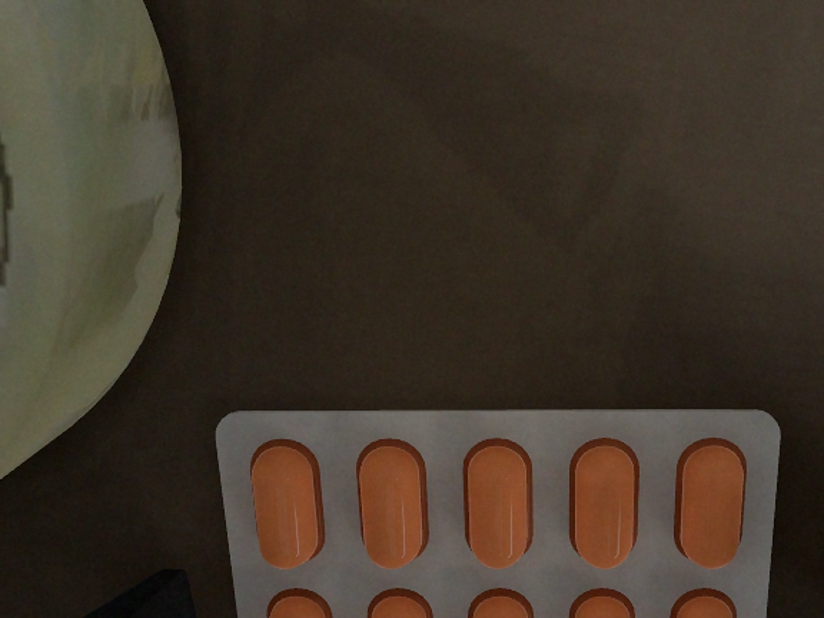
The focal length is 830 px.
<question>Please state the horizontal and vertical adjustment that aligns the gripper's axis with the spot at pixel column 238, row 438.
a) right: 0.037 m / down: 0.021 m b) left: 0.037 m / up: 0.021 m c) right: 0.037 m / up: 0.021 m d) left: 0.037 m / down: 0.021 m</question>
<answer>b)</answer>
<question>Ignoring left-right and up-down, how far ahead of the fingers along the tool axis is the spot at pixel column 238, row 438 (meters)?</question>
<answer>0.006 m</answer>
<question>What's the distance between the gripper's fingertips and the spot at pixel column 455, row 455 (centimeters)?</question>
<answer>2.1 cm</answer>
